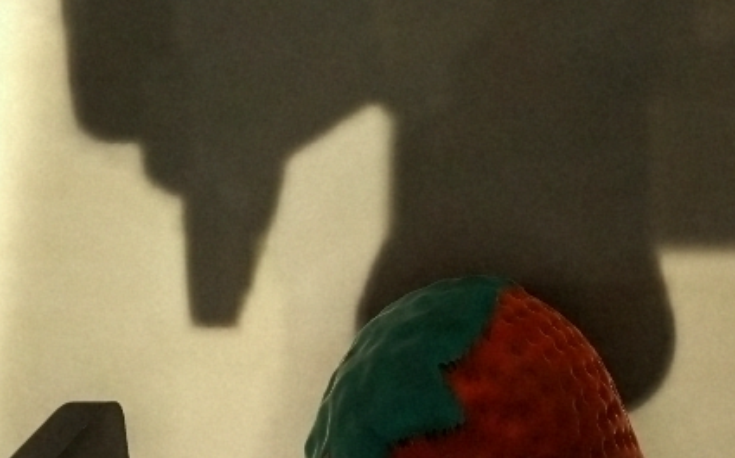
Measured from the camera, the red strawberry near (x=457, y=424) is 89 mm away.
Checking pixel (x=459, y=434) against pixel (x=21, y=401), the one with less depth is pixel (x=459, y=434).
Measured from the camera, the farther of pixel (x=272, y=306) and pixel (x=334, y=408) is pixel (x=272, y=306).
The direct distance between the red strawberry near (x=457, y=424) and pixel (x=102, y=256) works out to 67 mm.
